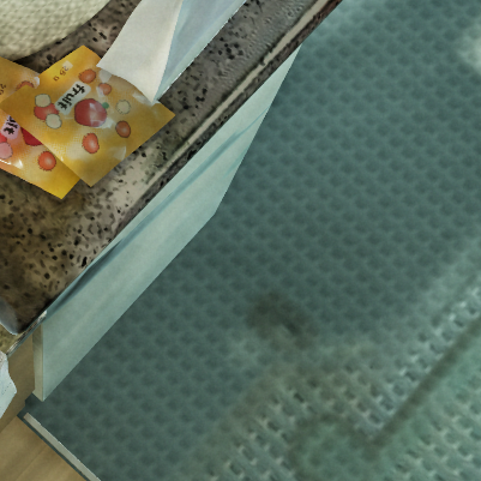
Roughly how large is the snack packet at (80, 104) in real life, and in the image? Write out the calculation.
Physical size ≈ 10.0 cm
Edges: (42, 72), (133, 150)
Apparent size = √((133 − 42)² + (150 − 72)²) = 120 px
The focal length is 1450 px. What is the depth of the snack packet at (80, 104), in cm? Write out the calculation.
Depth = focal length × physical size ÷ apparent size = 1450 × 10.0 ÷ 120 = 120.8 cm
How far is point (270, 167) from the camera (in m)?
2.217
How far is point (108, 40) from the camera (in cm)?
123.5
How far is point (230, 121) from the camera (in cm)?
143.5
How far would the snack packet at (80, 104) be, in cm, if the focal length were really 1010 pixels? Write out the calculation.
Depth = focal length × physical size ÷ apparent size = 1010 × 10.0 ÷ 120 = 84.2 cm
